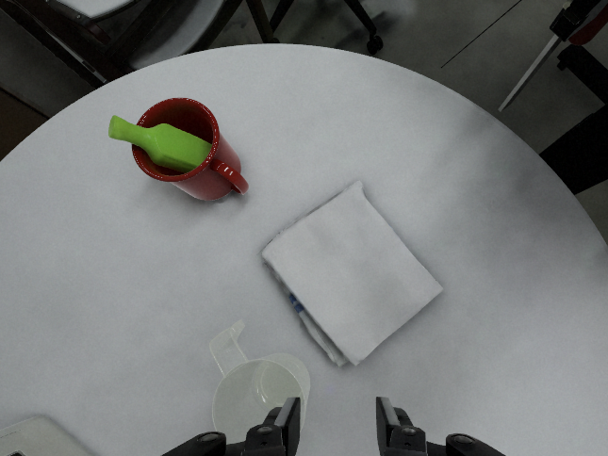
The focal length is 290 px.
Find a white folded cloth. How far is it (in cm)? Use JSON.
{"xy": [369, 286], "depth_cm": 32.7}
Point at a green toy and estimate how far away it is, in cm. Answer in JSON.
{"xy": [167, 138], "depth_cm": 30.0}
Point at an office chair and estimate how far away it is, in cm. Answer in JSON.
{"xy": [359, 11], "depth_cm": 112.3}
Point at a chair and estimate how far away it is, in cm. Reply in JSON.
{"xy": [104, 5], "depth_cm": 61.7}
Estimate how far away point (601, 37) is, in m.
1.17
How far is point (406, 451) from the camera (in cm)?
8.6
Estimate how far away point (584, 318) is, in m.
0.33
